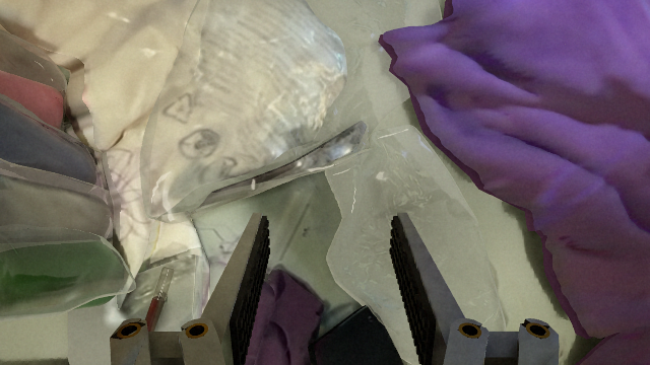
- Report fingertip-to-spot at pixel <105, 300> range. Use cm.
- 19.3 cm
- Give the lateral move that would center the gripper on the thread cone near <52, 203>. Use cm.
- 16.9 cm to the left
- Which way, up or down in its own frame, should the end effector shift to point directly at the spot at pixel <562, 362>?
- down
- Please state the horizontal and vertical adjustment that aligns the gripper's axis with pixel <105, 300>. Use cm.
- 15.6 cm to the left, 9.1 cm down
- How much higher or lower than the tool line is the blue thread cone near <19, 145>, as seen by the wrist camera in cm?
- 2.4 cm up
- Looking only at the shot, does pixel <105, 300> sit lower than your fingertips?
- yes
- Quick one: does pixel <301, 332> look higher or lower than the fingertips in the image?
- lower
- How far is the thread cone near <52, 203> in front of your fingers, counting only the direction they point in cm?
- 6.0 cm
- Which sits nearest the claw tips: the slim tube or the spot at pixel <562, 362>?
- the slim tube
